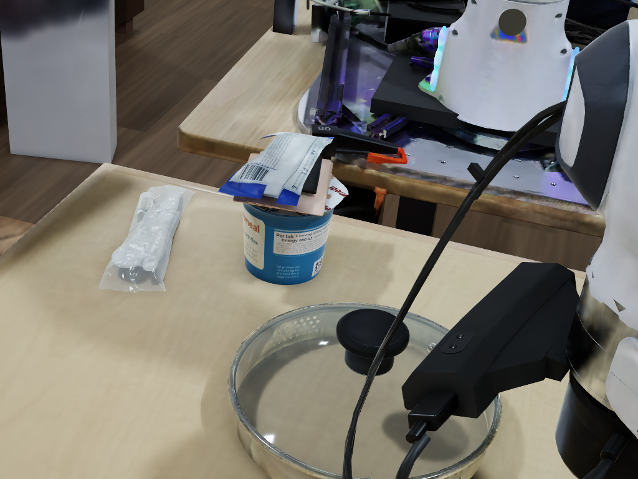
| the spot at [551, 414] depth value (cm) | 77.0 |
| distance between the spot at [551, 414] and the clear plastic packet at pixel [149, 268] (cm) | 36.6 |
| the clear plastic packet at pixel [149, 268] depth (cm) | 86.2 |
| the spot at [470, 98] distance to camera (cm) | 107.7 |
